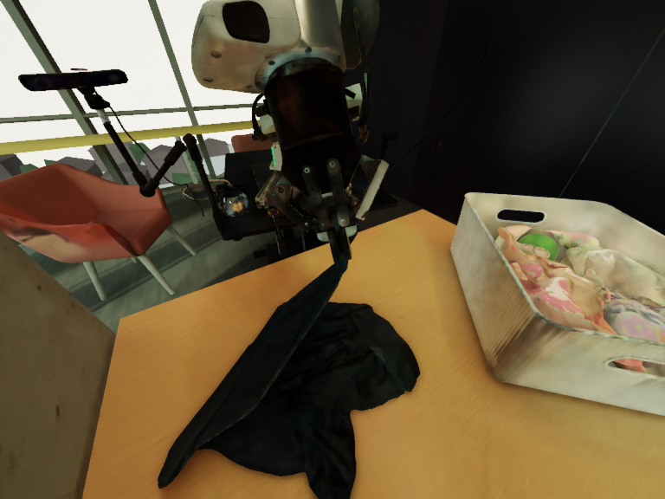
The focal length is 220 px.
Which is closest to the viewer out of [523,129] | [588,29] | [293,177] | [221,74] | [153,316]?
[221,74]

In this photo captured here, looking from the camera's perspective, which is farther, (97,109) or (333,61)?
(97,109)

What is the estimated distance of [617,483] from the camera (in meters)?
0.259

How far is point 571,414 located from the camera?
0.313m

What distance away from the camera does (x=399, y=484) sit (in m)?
0.262

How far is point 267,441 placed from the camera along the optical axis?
11.43 inches

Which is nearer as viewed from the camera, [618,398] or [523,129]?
[618,398]

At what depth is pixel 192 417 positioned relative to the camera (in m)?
0.318

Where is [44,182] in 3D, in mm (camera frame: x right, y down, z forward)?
(-1629, -380, 1240)

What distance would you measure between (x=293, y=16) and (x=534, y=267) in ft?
1.262

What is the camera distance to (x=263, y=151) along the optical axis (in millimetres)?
1407

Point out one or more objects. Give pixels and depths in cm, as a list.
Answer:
- dark cloth [253,419]: 30.9 cm
- chair [62,232]: 106.0 cm
- shiny rounded container [232,208]: 71.2 cm

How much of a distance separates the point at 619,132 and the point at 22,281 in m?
2.252

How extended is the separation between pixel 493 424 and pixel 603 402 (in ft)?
0.560

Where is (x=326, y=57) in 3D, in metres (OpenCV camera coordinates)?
(-0.005, -0.162, 0.185)

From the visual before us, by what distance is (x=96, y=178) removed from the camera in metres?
1.421

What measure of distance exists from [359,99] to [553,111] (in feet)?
6.067

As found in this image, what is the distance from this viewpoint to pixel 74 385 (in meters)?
0.309
